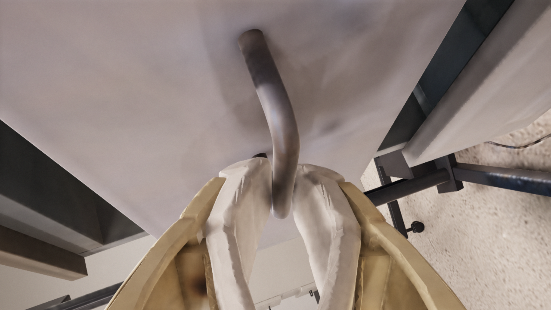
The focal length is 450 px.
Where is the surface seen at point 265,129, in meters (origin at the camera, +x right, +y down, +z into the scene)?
(-0.004, -0.010, 0.175)

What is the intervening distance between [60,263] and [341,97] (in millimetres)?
303

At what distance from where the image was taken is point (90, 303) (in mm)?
1081

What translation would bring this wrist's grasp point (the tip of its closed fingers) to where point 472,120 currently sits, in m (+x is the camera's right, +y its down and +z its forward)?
(0.166, -0.039, 0.209)

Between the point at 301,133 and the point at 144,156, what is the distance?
6.7 centimetres

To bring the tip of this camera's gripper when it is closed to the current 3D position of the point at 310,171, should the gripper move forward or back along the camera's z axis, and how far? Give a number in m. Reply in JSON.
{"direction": "back", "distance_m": 0.023}

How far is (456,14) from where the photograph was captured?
0.145 metres

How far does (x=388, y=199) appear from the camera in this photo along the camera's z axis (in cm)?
118.5

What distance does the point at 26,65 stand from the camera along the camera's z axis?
0.323 ft

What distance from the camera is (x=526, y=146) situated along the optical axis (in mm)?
1049

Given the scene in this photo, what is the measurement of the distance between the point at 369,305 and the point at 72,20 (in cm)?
10.6

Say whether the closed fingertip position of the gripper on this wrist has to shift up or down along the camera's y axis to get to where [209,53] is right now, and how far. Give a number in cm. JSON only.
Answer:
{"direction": "up", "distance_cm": 3.6}

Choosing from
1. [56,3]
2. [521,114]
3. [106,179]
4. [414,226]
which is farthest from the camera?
[414,226]

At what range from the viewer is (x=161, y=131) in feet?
0.482

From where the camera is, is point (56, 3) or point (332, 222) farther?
point (332, 222)

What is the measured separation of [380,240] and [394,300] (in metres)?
0.018

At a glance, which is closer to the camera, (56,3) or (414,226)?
(56,3)

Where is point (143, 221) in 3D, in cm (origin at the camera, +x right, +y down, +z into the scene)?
(-6.6, 3.4, 22.6)

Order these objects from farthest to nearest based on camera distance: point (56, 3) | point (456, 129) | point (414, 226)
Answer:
point (414, 226), point (456, 129), point (56, 3)

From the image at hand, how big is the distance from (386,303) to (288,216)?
0.683 feet

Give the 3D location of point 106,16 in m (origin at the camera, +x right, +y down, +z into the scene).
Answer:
(-0.035, -0.029, 0.093)

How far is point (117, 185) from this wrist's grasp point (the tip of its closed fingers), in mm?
64

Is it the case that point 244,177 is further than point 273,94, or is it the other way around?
point 244,177

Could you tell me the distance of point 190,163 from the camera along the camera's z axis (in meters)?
0.179

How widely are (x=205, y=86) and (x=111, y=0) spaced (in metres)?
0.044

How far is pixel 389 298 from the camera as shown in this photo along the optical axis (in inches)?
4.92

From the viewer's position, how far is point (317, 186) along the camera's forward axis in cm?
13.9
